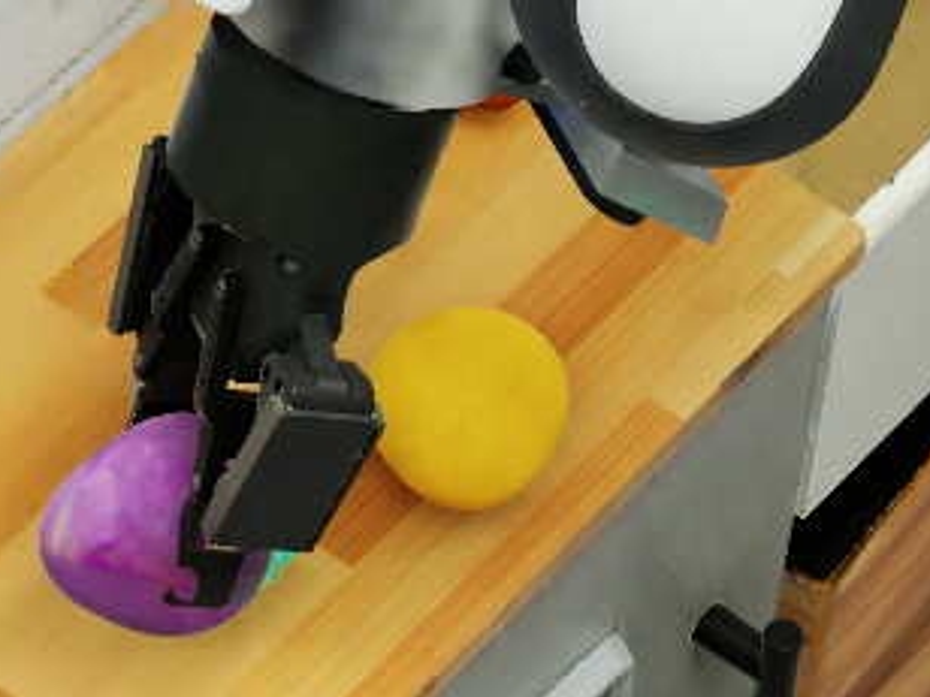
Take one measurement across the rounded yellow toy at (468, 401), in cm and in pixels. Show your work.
Physical span ≈ 6.5 cm
Endpoints: (468, 307), (468, 509)
Apparent span = 509 - 307 = 202 px
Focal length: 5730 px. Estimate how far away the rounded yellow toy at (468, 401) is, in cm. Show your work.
Depth = focal length · physical span / apparent span = 5730 · 6.5 / 202 = 184.4 cm
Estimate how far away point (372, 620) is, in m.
1.83
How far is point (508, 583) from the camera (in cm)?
184.0
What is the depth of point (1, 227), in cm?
191.9
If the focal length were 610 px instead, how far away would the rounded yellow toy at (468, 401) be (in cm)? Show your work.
Depth = focal length · physical span / apparent span = 610 · 6.5 / 202 = 19.6 cm
